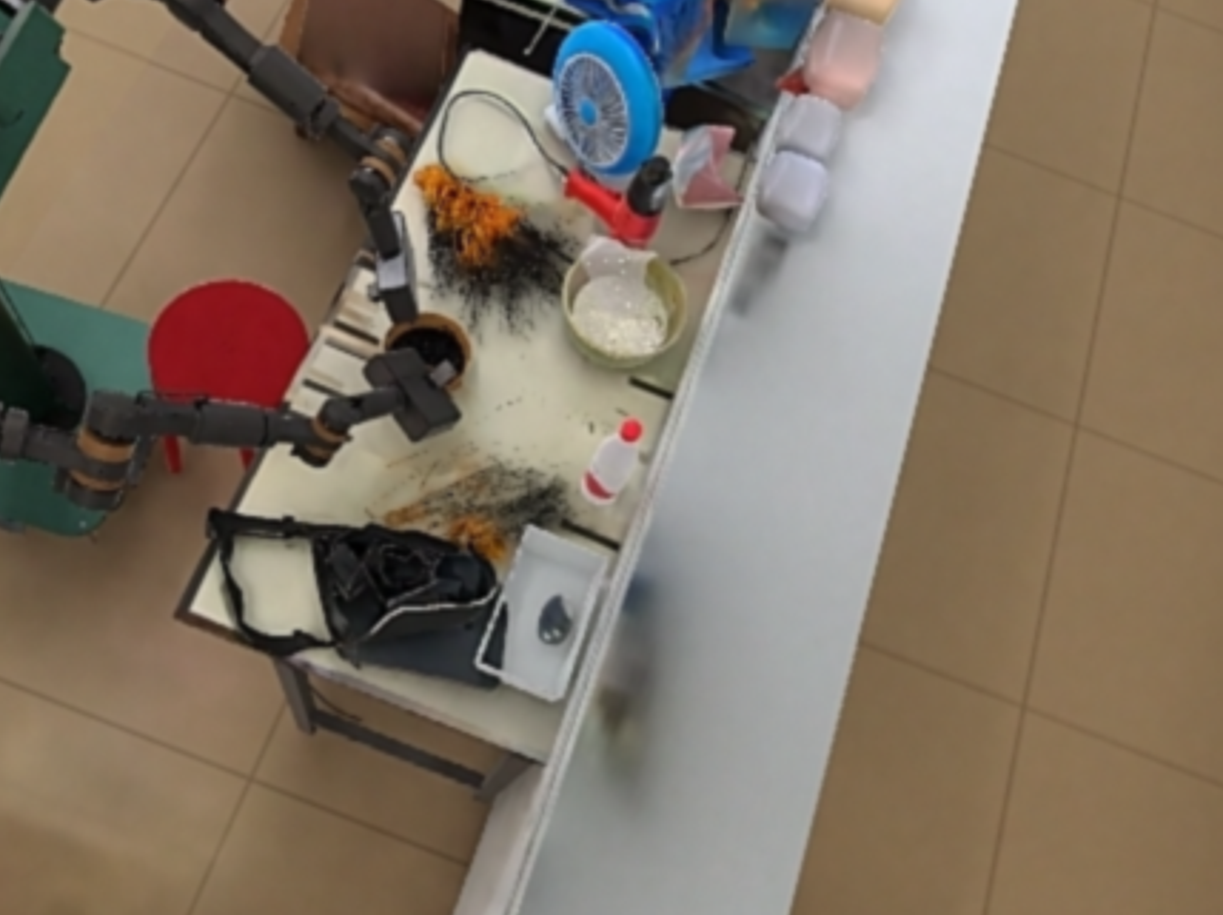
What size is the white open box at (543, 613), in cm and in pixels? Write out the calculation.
Actual span ≈ 23.7 cm
Endpoints: (516, 686), (571, 541)
Span in the image = √((571 - 516)² + (686 - 541)²) = 155 px
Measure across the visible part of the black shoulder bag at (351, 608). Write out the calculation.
Actual span ≈ 20.2 cm
Endpoints: (345, 660), (362, 527)
Span in the image = √((362 - 345)² + (660 - 527)²) = 134 px
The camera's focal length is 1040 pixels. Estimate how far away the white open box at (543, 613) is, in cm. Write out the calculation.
Depth = focal length × actual span / span in the image = 1040 × 23.7 / 155 = 159.0 cm
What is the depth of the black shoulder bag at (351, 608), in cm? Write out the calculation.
Depth = focal length × actual span / span in the image = 1040 × 20.2 / 134 = 156.8 cm
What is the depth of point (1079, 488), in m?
2.687
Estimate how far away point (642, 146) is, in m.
1.742
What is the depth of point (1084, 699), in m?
2.496
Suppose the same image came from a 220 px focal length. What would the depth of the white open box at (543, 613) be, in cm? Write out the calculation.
Depth = focal length × actual span / span in the image = 220 × 23.7 / 155 = 33.6 cm
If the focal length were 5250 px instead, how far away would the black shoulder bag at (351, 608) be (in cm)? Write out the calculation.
Depth = focal length × actual span / span in the image = 5250 × 20.2 / 134 = 791.4 cm
